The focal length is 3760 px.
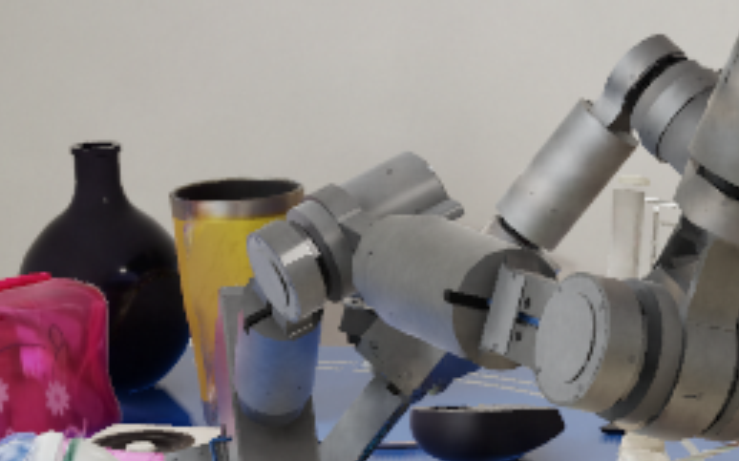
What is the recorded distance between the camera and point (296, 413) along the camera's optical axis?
202.9 centimetres

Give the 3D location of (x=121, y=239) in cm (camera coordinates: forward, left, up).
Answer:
(267.7, 17.6, -0.6)

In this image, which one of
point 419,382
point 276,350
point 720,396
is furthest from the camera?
point 419,382

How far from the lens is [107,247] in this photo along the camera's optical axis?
267.1 centimetres

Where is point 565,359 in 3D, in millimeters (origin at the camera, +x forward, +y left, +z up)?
(1710, -89, -59)

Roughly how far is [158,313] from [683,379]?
101.7cm

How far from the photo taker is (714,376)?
171.0 centimetres

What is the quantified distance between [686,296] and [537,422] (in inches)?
28.75

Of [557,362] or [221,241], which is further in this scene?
[221,241]

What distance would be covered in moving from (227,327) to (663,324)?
416mm

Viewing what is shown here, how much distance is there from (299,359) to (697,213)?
335mm

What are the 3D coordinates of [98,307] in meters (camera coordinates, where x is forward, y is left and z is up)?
(2.586, 0.186, -0.053)

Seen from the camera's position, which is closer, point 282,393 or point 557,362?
point 557,362

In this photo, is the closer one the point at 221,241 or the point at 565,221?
the point at 565,221

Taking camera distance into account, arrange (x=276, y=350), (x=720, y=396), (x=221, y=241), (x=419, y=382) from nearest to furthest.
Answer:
1. (x=720, y=396)
2. (x=276, y=350)
3. (x=419, y=382)
4. (x=221, y=241)

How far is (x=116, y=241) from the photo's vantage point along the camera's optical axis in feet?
8.774

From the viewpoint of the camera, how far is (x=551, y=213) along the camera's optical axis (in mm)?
2169

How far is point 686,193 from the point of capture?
1706mm

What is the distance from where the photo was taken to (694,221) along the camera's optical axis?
1.696 m

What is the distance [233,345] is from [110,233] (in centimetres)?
63.5

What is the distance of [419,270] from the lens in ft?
5.919

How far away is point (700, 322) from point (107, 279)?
1.010 metres

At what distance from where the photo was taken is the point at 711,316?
5.620 feet
